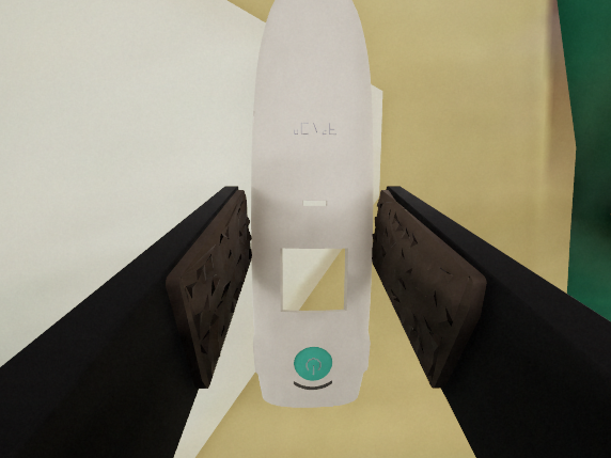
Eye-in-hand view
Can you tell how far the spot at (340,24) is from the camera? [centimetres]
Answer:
7.2 cm
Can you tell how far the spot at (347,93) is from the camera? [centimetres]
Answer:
7.2 cm
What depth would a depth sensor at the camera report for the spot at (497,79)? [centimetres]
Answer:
12.7 cm
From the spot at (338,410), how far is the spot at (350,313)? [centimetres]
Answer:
10.1 cm
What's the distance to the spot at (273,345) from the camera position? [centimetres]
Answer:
7.7 cm
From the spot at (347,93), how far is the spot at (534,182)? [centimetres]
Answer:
12.2 cm
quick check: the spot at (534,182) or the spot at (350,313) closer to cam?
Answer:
the spot at (350,313)
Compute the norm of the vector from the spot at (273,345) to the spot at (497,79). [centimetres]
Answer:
16.1 cm
